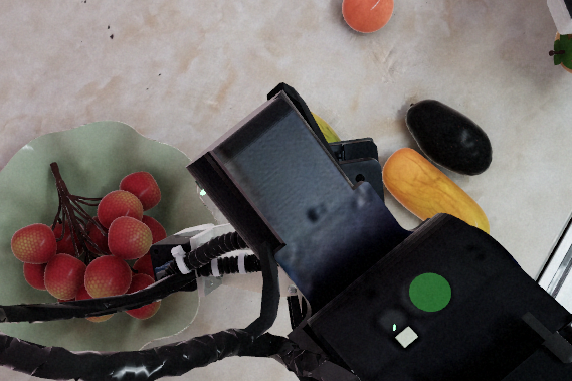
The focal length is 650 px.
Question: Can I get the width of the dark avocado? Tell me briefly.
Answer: The width across the dark avocado works out to 5.0 cm.

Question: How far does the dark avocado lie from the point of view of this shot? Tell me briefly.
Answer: The dark avocado appears at a camera distance of 59.3 cm.

